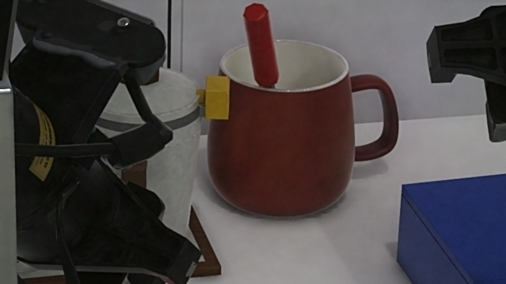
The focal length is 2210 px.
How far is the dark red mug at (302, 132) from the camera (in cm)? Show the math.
Actual span ≈ 11.4 cm
Endpoints: (287, 217), (318, 44)
Span in pixels = √((318 − 287)² + (217 − 44)²) = 176 px
Distance from the camera = focal length × actual span / span in pixels = 2210 × 11.4 / 176 = 143.1 cm
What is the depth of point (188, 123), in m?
1.265
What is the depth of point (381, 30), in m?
1.462
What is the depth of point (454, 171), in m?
1.433
